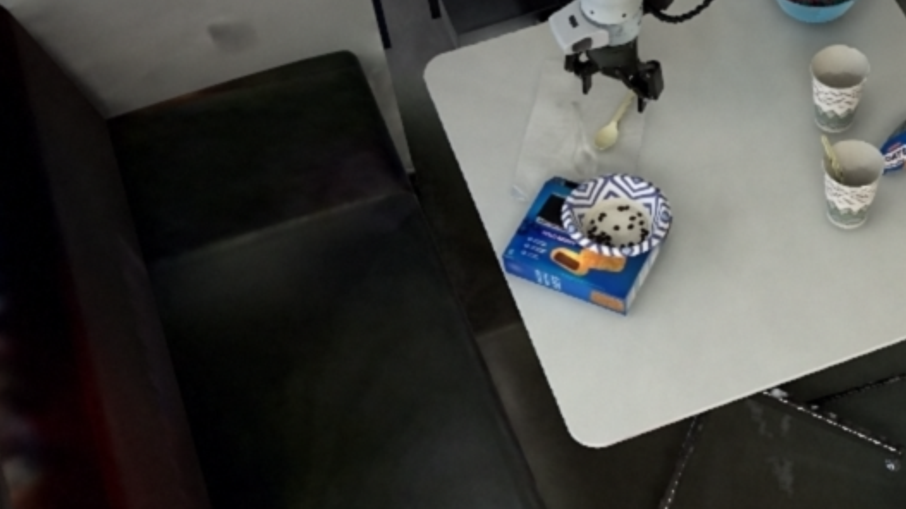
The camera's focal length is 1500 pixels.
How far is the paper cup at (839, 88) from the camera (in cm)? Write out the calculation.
Real size: about 13.3 cm
Edges: (839, 44), (839, 132)
Size in pixels = 132 - 44 = 88 px
Depth = focal length * real size / size in pixels = 1500 * 13.3 / 88 = 226.7 cm
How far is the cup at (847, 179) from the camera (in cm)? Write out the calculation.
Real size: about 12.9 cm
Edges: (832, 221), (862, 141)
Size in pixels = sqrt((862 - 832)^2 + (221 - 141)^2) = 85 px
Depth = focal length * real size / size in pixels = 1500 * 12.9 / 85 = 227.6 cm
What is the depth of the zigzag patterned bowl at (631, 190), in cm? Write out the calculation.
Real size: about 15.4 cm
Edges: (562, 214), (670, 214)
Size in pixels = 670 - 562 = 108 px
Depth = focal length * real size / size in pixels = 1500 * 15.4 / 108 = 213.9 cm
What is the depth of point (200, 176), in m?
2.616
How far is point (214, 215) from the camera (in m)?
2.571
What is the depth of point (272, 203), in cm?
258.2
